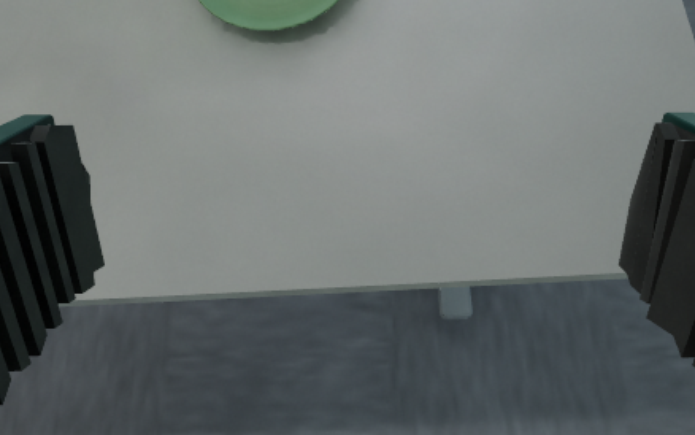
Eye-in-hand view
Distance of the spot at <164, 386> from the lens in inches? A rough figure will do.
Somewhere near 47 in.

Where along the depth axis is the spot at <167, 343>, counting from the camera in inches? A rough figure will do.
48 in, roughly.

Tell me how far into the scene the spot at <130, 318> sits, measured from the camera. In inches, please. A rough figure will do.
It's 49 in away.

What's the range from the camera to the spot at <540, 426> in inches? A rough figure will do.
The camera is 45 in from the spot at <540, 426>.

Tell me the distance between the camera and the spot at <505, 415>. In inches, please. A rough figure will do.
About 45 in from the camera.

